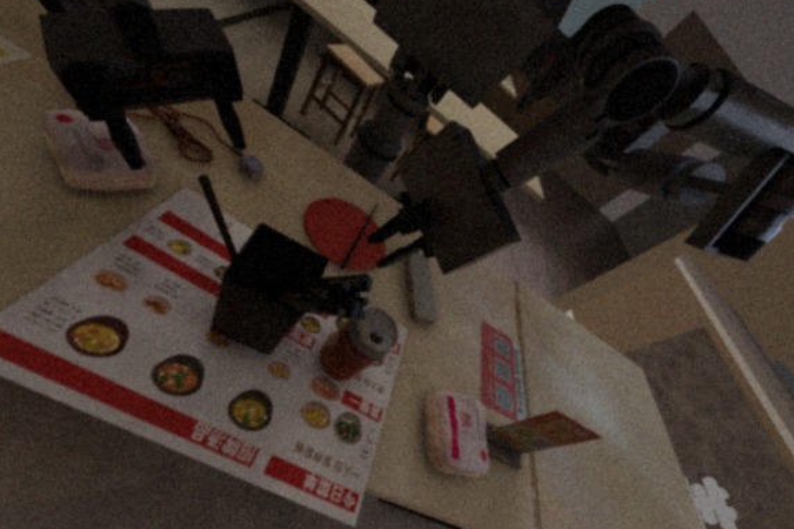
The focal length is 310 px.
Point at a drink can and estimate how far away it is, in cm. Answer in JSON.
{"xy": [346, 353], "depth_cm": 38.3}
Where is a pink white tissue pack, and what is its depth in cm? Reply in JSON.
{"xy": [461, 418], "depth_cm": 46.9}
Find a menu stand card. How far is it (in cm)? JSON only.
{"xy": [513, 436], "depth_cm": 50.9}
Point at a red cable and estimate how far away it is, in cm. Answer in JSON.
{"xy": [251, 168], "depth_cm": 53.7}
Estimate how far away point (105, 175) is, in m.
0.386
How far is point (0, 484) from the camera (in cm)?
70.2
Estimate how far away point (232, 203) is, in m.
0.507
